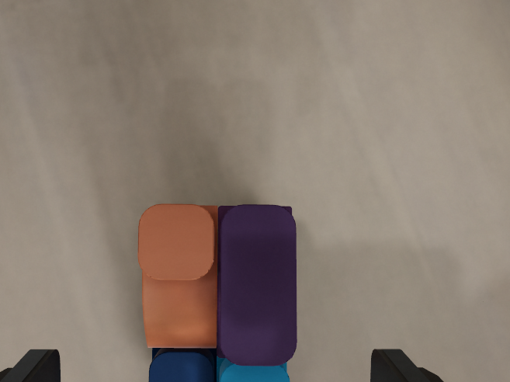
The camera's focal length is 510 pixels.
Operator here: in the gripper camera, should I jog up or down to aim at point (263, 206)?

up

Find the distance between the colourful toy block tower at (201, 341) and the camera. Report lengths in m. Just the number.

0.226

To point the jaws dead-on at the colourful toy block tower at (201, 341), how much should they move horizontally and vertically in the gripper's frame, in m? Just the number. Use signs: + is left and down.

0.007, 0.021

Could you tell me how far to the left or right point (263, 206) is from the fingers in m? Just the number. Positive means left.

-0.018

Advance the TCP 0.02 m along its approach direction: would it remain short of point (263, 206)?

yes

